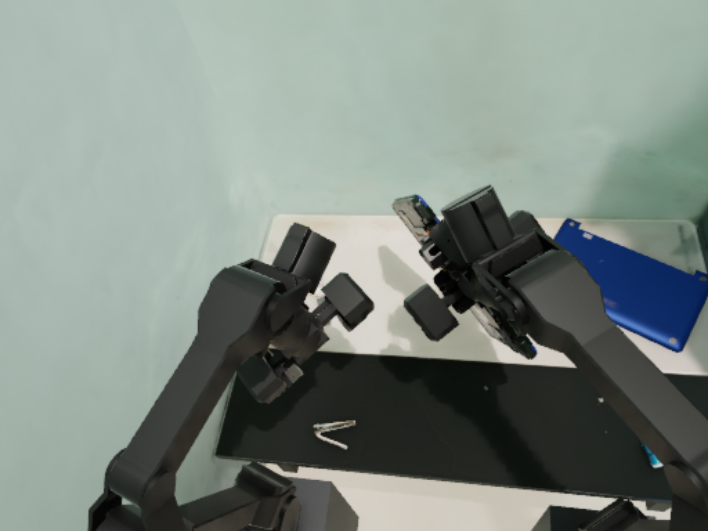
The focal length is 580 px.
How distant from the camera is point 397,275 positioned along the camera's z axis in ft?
3.498

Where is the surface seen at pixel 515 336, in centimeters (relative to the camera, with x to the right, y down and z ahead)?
(21.3, 9.4, 76.8)

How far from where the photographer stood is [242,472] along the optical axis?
748 millimetres

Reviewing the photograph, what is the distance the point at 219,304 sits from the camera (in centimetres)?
54.5

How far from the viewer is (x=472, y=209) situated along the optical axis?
55.9 cm

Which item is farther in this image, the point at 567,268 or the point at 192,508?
the point at 192,508

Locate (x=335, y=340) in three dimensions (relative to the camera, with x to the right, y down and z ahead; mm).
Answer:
(-33, 132, 1013)

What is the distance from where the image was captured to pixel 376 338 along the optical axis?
1004mm

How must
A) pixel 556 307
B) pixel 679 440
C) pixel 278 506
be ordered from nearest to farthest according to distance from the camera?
pixel 679 440
pixel 556 307
pixel 278 506

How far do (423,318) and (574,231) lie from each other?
0.507 metres

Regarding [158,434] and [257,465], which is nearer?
[158,434]

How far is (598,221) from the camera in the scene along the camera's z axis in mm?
1067

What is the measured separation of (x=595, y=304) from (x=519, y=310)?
2.45 inches

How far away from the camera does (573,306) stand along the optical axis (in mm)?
494

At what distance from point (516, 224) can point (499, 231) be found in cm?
13.9

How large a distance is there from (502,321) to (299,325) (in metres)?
0.290

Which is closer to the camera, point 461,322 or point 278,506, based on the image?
point 278,506

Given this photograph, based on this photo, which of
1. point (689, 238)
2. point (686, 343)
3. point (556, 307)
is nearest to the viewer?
point (556, 307)

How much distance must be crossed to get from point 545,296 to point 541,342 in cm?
4.7

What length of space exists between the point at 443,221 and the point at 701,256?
0.604m

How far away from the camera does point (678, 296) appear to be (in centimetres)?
95.7

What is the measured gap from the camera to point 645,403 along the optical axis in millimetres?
447

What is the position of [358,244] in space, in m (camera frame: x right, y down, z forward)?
(0.010, -0.041, 1.117)
